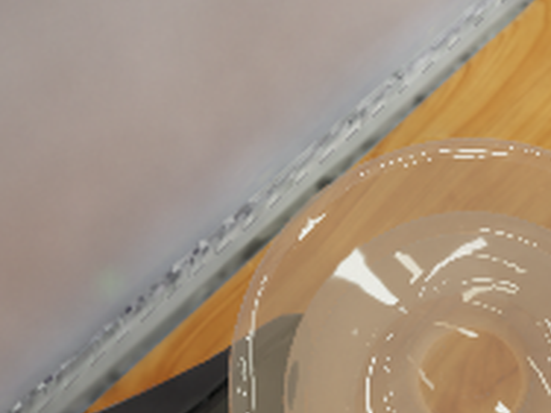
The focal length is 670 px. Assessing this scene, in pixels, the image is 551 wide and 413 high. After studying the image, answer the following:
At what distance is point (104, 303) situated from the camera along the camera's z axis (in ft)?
1.201

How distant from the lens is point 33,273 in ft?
1.013

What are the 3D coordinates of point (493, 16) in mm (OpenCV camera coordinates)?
(160, -140, 473)

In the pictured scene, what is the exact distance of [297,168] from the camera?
43.0 cm

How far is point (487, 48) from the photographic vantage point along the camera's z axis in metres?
0.441

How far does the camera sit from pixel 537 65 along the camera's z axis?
432 millimetres

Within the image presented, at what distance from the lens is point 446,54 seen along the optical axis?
45.8 centimetres

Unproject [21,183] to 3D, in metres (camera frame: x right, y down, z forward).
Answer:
(-0.086, -0.007, 0.270)

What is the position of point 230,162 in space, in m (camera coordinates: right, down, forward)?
(-0.020, -0.023, 0.369)

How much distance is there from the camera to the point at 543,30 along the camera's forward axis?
447mm

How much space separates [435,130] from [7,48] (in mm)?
255

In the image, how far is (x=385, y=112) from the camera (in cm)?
43.7

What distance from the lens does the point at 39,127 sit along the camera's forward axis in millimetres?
259

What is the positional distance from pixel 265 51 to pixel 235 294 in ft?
0.420
